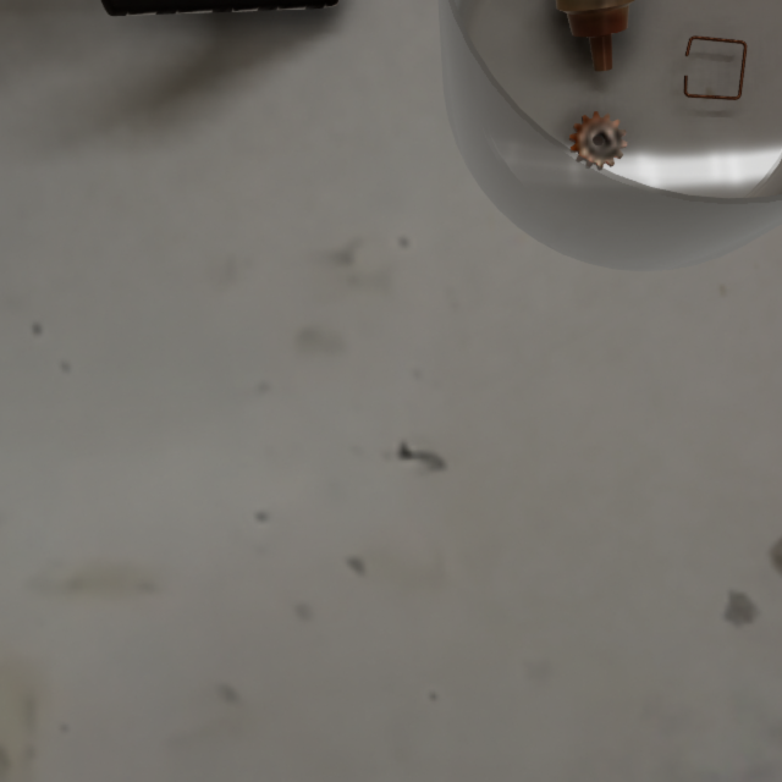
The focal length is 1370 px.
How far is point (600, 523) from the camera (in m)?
0.28
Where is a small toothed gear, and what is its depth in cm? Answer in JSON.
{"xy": [600, 124], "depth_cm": 27.4}
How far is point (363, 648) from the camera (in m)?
0.28
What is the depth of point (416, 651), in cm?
27.6
